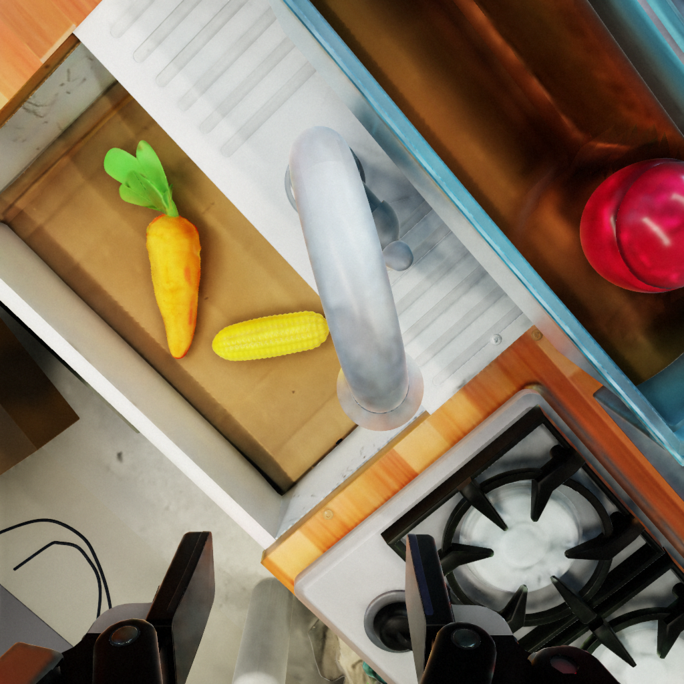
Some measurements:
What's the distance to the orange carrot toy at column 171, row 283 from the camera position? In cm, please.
About 41 centimetres.

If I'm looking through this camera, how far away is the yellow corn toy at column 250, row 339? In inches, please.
Its depth is about 17 inches.

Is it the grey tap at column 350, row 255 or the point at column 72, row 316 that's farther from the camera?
The point at column 72, row 316 is farther.

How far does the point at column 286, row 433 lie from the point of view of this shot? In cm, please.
Estimated at 47 centimetres.

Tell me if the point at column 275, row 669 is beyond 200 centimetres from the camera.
no

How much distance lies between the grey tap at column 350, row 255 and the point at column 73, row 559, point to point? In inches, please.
That's roughly 42 inches.

